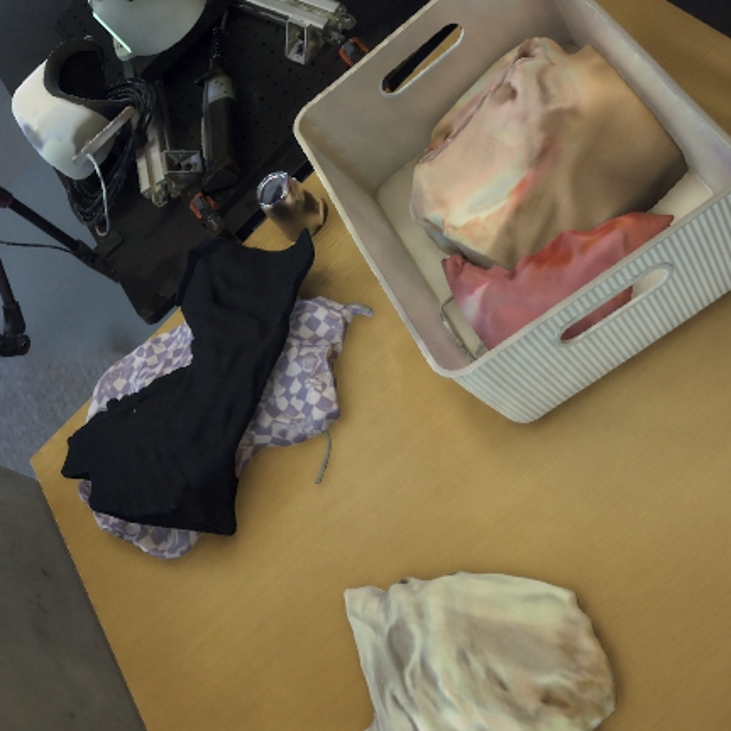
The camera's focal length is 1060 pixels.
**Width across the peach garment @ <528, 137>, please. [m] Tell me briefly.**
It's about 0.24 m across.

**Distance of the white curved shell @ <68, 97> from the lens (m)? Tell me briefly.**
Depth: 1.38 m.

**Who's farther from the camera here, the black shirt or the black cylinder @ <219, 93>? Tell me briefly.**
Farther: the black cylinder

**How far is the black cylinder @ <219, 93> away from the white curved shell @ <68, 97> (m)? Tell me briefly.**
Approximately 0.20 m.

